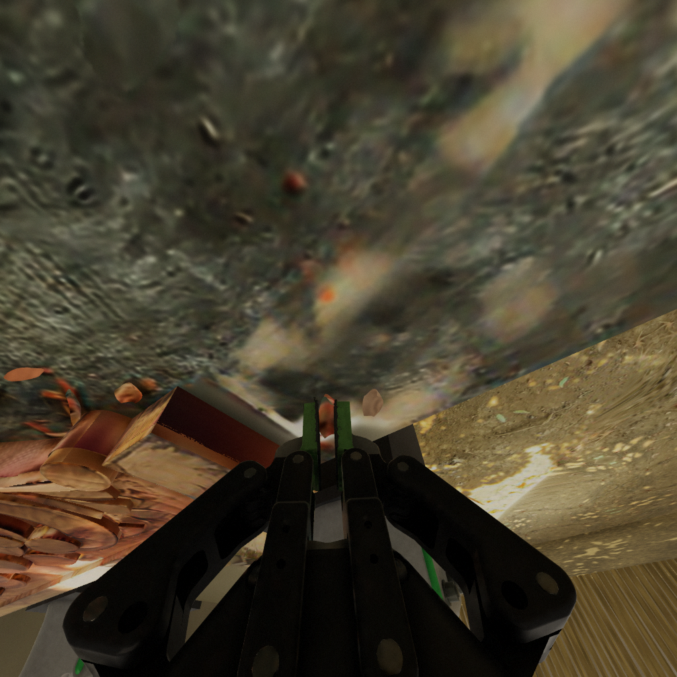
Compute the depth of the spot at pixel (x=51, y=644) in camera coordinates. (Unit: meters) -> 0.438 meters
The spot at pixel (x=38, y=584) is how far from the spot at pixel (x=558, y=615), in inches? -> 22.4 inches
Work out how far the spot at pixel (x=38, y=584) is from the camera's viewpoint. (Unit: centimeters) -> 34.3 centimeters
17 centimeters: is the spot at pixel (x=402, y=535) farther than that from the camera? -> yes
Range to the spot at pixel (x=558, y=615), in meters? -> 0.066 meters
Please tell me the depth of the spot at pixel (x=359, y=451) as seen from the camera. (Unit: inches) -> 4.5 inches
